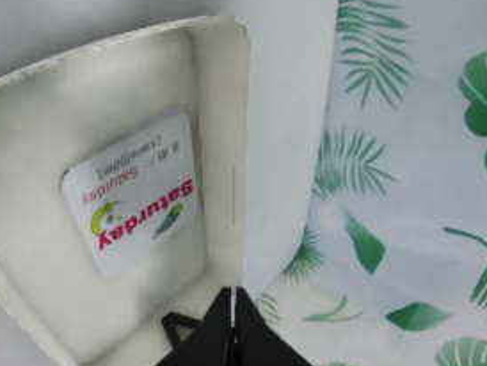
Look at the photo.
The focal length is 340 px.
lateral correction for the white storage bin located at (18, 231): 5 in to the left
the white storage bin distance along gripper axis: 2 in
